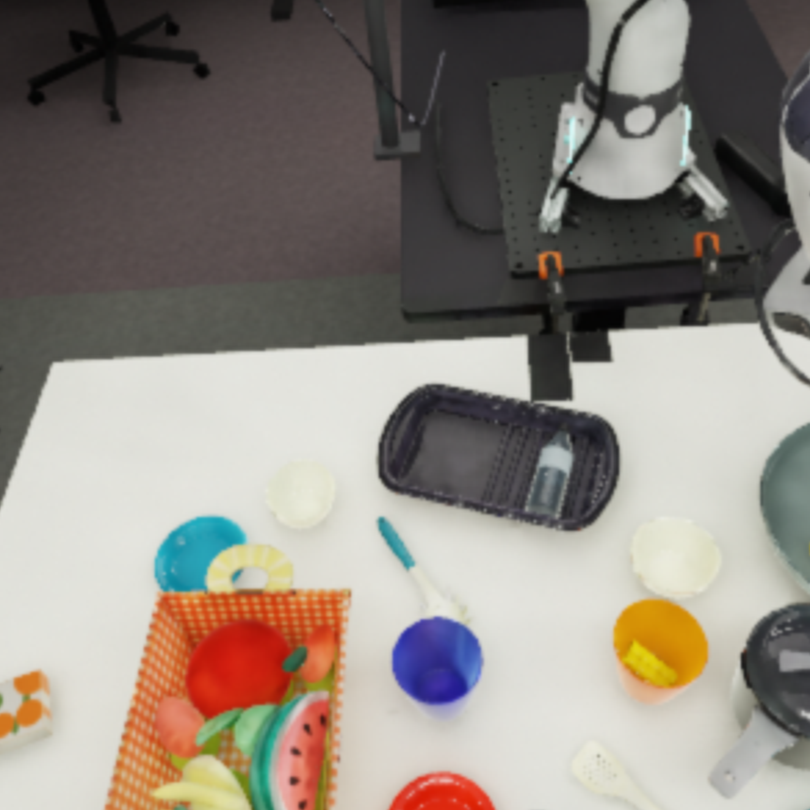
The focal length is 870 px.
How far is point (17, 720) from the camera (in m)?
0.800
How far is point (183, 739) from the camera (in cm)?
71.5
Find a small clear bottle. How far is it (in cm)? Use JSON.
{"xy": [548, 463], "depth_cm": 91.0}
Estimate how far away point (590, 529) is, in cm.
89.6
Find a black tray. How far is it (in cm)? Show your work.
Position in the image: (496, 435)
Edges: (381, 432), (619, 480)
Apparent size = sqrt((619 - 381)**2 + (480 - 432)**2) = 243 px
Actual size ~ 25.8 cm
Depth = focal length * actual size / apparent size = 870 * 25.8 / 243 = 92.4 cm
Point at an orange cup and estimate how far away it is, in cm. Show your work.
Position in the image: (667, 626)
Edges: (660, 600), (660, 704)
Apparent size = 704 - 600 = 104 px
Actual size ~ 8.6 cm
Depth = focal length * actual size / apparent size = 870 * 8.6 / 104 = 71.9 cm
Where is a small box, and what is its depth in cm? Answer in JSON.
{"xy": [26, 698], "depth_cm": 81.3}
